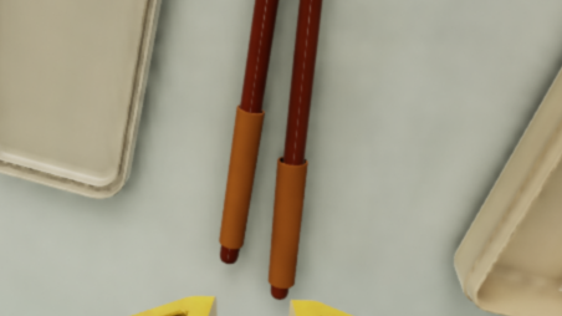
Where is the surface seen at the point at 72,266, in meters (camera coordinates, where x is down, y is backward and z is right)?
(0.044, -0.192, -0.084)

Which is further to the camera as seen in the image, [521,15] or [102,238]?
[102,238]

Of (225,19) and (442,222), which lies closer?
(225,19)

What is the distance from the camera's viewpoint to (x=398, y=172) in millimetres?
172

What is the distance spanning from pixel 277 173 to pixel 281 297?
0.05m

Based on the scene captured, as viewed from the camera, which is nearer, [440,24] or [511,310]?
[440,24]

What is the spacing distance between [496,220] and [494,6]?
6.5 cm

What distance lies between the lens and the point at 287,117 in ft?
0.52

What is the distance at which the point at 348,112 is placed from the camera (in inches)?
6.39

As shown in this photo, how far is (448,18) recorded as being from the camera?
0.489 feet

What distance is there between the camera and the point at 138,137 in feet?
0.55

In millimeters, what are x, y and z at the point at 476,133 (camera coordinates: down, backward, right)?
(-8, -166, 64)

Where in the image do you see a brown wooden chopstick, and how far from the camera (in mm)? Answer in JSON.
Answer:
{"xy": [287, 263], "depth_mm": 180}

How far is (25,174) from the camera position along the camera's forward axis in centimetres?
16.6

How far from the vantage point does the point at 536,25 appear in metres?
0.15

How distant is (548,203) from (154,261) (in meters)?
0.14

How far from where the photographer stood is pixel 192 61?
15.5cm

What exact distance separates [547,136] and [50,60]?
15.1cm
